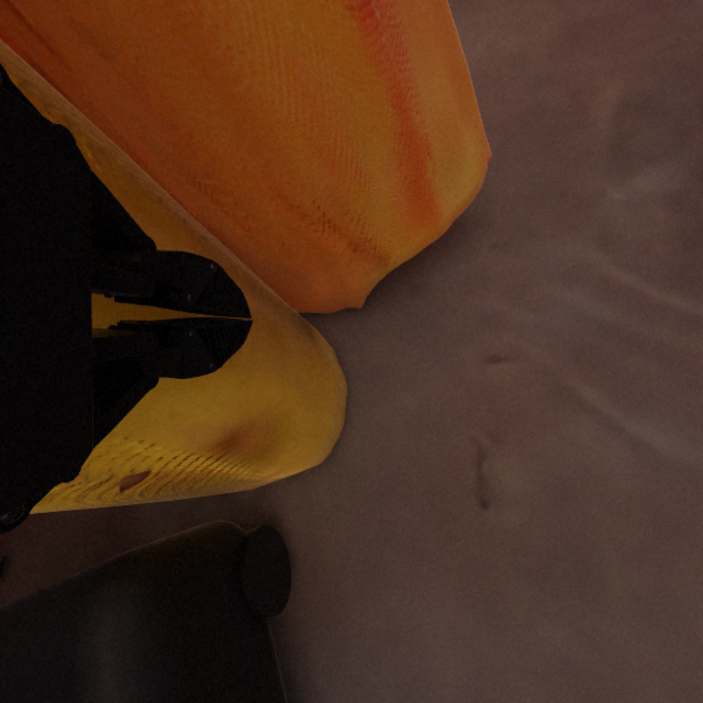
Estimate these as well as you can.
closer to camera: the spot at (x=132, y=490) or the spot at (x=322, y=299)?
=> the spot at (x=132, y=490)
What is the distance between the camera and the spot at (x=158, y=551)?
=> 290 millimeters
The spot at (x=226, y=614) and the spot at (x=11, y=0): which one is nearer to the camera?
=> the spot at (x=11, y=0)
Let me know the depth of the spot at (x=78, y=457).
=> 69 millimeters
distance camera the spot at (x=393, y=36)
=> 241 millimeters
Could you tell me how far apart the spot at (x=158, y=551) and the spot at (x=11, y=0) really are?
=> 421 millimeters
